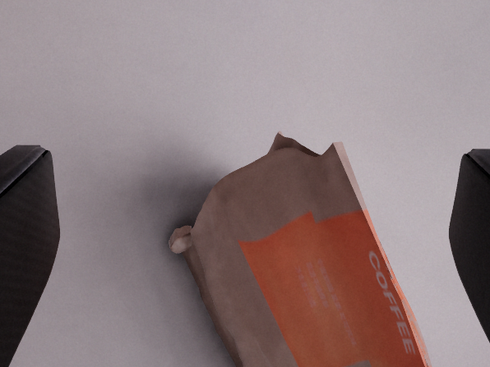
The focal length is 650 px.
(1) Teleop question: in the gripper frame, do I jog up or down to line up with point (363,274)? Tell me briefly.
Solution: The gripper should go down.
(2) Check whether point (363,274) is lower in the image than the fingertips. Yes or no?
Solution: Yes.
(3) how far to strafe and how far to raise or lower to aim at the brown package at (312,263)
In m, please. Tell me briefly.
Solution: Just 0.023 meters to the right and 0.113 meters down.
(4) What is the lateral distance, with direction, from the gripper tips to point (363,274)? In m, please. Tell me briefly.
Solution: Should be 0.041 meters to the right.
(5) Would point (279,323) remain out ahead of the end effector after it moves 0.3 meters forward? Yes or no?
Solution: No
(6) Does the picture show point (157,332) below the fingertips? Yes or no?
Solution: Yes.
